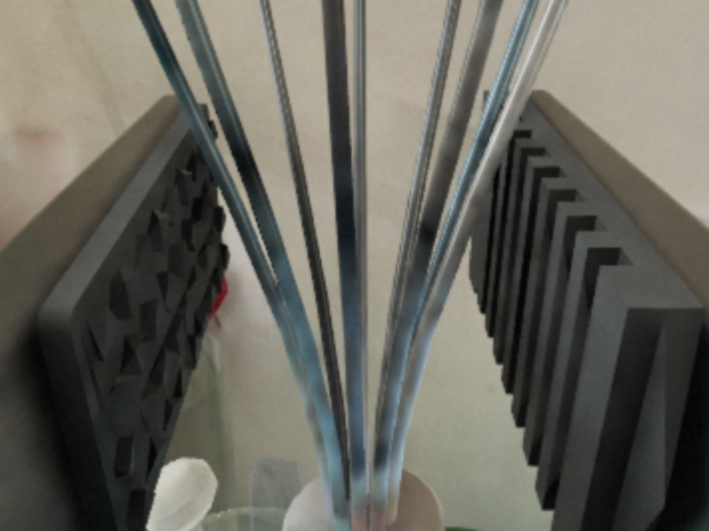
Comparing the spot at pixel (210, 218) with the white scoop at (198, 484), the object at greater depth is the white scoop at (198, 484).
Seen from the camera, the spot at pixel (562, 442) lies at a depth of 48 millimetres.
The spot at pixel (180, 132) is at a depth of 58 millimetres.
